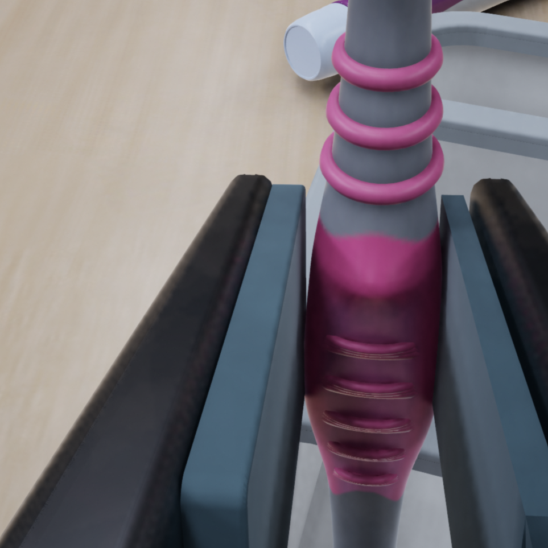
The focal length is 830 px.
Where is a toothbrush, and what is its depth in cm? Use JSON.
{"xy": [369, 185], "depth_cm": 6.5}
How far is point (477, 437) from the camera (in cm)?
5.1
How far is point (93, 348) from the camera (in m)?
0.260
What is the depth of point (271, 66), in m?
0.369
